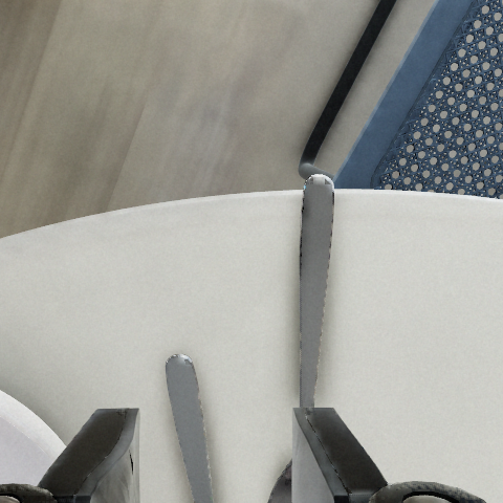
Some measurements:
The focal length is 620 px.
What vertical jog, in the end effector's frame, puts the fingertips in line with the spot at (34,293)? 1.4 cm up.
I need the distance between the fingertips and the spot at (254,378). 17.9 cm.
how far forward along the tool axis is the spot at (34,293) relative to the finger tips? 16.9 cm.
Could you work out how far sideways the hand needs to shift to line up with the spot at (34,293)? 8.1 cm to the left.
